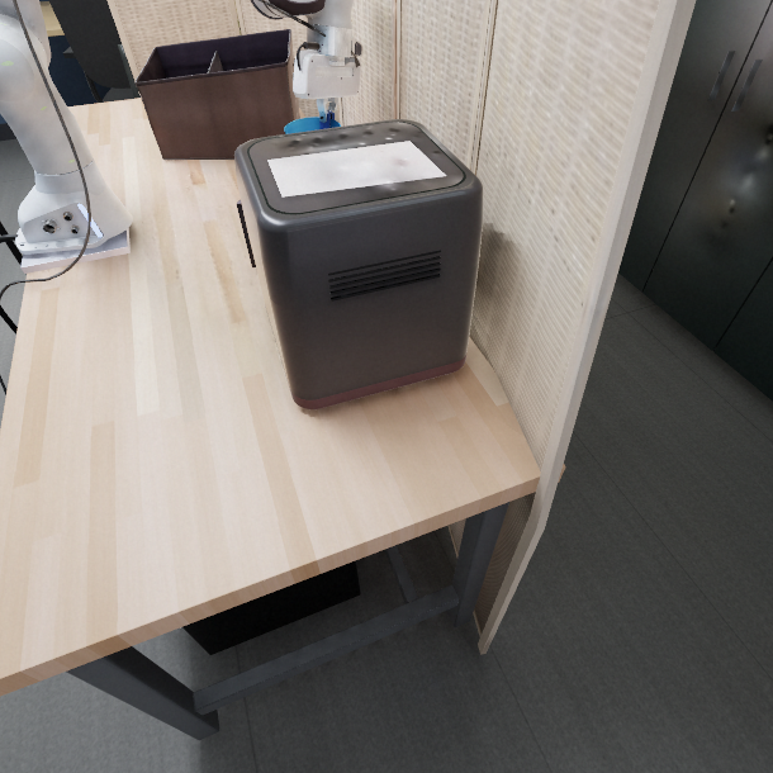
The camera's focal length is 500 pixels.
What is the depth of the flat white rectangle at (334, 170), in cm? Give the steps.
Real size ≈ 20.0 cm
Endpoints: (275, 178), (428, 158)
Apparent size = √((428 − 275)² + (178 − 158)²) = 154 px
Distance from the camera = focal length × real size / apparent size = 500 × 20.0 / 154 = 64.9 cm
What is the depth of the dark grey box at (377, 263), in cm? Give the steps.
Real size ≈ 39.0 cm
Endpoints: (345, 125), (406, 384)
Apparent size = √((406 − 345)² + (384 − 125)²) = 266 px
Distance from the camera = focal length × real size / apparent size = 500 × 39.0 / 266 = 73.3 cm
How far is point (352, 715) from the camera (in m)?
1.170
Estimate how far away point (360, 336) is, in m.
0.695
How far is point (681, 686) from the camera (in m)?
1.208
